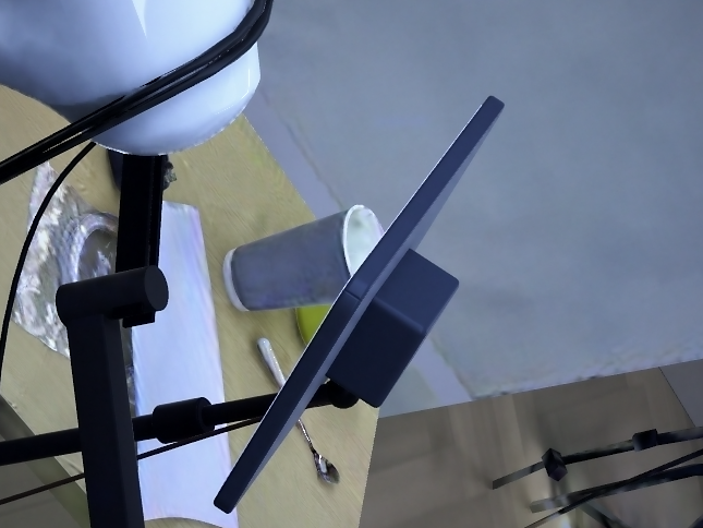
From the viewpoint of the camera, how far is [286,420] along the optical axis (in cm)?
198.9

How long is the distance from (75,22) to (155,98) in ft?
0.175

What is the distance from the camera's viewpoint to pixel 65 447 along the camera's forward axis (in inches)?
88.63

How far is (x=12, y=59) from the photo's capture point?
1451 mm

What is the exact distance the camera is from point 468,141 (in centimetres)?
214.9

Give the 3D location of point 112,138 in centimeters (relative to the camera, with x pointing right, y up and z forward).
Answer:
(-11.8, 6.2, 145.7)

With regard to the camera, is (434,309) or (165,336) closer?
(434,309)

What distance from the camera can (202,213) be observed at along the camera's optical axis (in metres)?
2.713

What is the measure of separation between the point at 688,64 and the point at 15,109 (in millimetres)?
1355

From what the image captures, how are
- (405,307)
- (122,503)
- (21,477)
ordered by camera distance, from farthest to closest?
(21,477), (405,307), (122,503)

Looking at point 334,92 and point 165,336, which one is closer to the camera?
point 165,336

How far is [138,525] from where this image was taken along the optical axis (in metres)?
1.641

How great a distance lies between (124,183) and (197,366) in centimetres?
95.9

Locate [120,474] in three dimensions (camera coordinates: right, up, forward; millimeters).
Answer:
(-129, -117, 1637)

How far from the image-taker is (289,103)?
12.400 ft

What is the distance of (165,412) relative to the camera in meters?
2.208

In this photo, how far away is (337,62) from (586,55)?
31.9 centimetres
